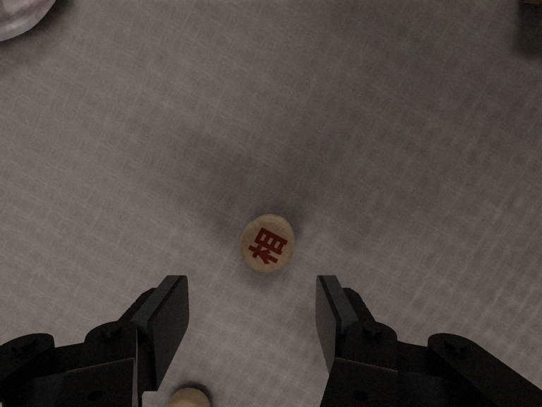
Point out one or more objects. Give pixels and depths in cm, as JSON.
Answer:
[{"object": "wooden disc", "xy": [260, 238], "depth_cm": 14.5}]

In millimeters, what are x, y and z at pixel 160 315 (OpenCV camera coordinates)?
(-33, 33, 100)

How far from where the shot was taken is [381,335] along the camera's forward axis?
8.5 centimetres

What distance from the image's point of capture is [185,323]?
0.419 feet

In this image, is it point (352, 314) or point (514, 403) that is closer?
point (514, 403)

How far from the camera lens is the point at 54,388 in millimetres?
79

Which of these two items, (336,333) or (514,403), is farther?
(336,333)

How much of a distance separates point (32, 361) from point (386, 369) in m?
0.077

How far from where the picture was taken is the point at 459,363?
0.074 metres

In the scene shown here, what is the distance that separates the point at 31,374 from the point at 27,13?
156 mm

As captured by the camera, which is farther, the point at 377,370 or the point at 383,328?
the point at 383,328

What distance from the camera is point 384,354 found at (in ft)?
0.254

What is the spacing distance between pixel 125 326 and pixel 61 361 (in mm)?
16

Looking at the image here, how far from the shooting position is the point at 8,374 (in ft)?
0.232

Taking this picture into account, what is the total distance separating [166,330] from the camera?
10.6 centimetres

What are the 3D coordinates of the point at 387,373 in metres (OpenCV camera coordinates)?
(0.022, 0.032, 0.064)

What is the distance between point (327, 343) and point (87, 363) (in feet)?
0.222

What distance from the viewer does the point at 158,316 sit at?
0.098 m
